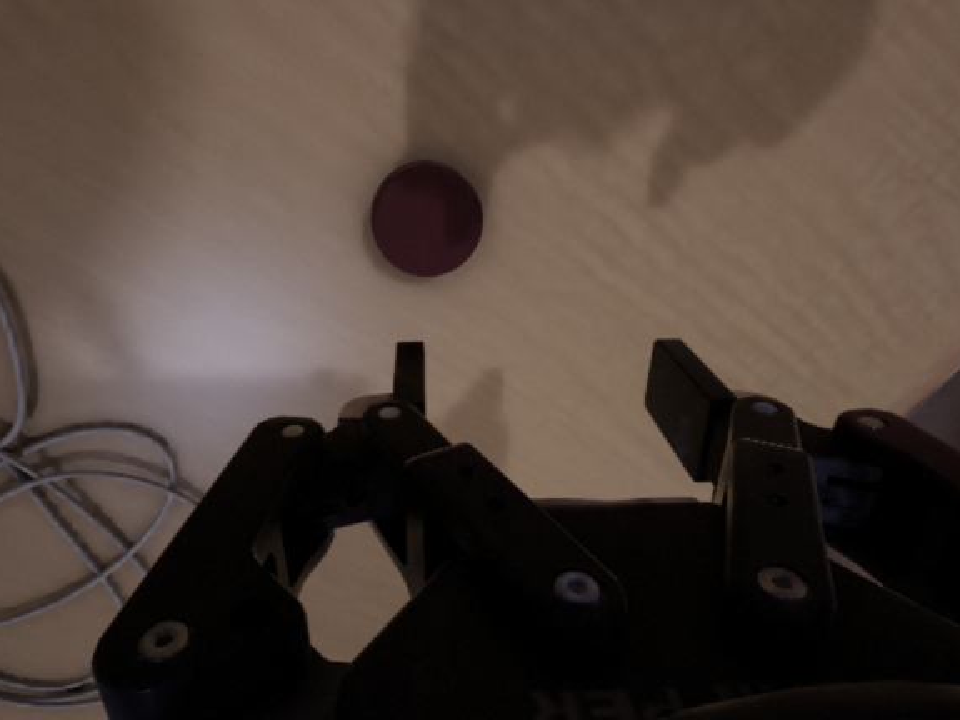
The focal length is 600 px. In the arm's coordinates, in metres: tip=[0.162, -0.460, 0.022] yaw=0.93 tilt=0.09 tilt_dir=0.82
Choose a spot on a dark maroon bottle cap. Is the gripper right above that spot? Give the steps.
Dark maroon bottle cap: pixel (437, 202)
Where the gripper would land: (485, 286)
Gap right in the image ~ -0.021 m
Gap up in the image ~ 0.036 m
Image right, in the arm's axes = (cos(yaw), sin(yaw)) = (cos(0.93), sin(0.93)) = (0.598, 0.802)
Image up, in the arm's axes = (-sin(yaw), cos(yaw)) = (-0.802, 0.598)
Move = gap right * image right + gap up * image up = -0.021 * (0.598, 0.802) + 0.036 * (-0.802, 0.598) = (-0.041, 0.005) m
Goal = tip + move = (0.162, -0.460) + (-0.041, 0.005) = (0.121, -0.455) m
Distance to move = sqrt((-0.041)**2 + 0.005**2) = 0.041 m
Lined up (within 0.02 m)? 0.041 >= 0.02, so no
